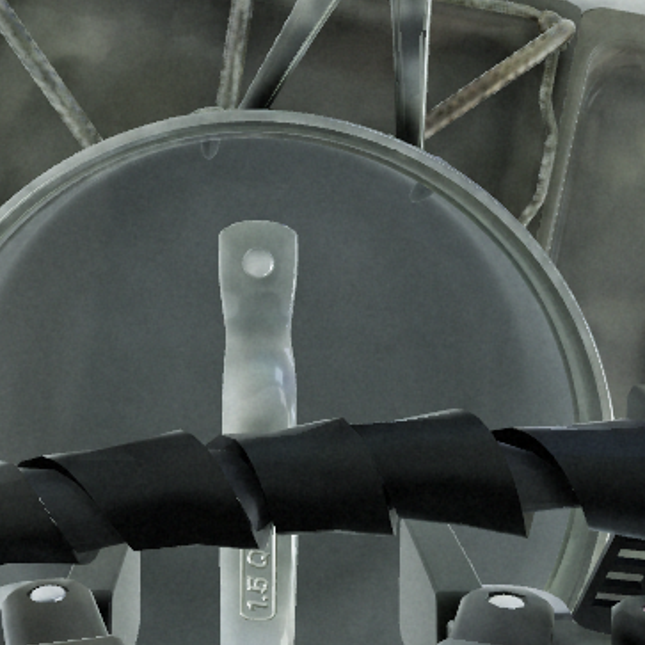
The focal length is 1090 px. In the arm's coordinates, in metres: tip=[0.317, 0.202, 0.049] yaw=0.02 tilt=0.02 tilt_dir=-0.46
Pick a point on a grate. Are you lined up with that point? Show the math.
Grate: pixel (230, 80)
Spot straight below the gripper: (265, 520)
Gap right in the picture ≈ -0.007 m
Gap up in the picture ≈ 0.093 m
Picture right, in the arm's axes = (cos(yaw), sin(yaw)) = (cos(0.02), sin(0.02)) = (1.000, 0.020)
Picture up, in the arm's axes = (-sin(yaw), cos(yaw)) = (-0.020, 1.000)
Move = gap right × picture right + gap up × picture up = -0.007 × (1.000, 0.020) + 0.093 × (-0.020, 1.000) = (-0.009, 0.093) m
New position = tip + move = (0.317, 0.202) + (-0.009, 0.093) = (0.308, 0.295) m
Distance to move = √((-0.009)² + 0.093²) = 0.093 m
Lined up (within 0.02 m)? 0.093 ≥ 0.02, so no
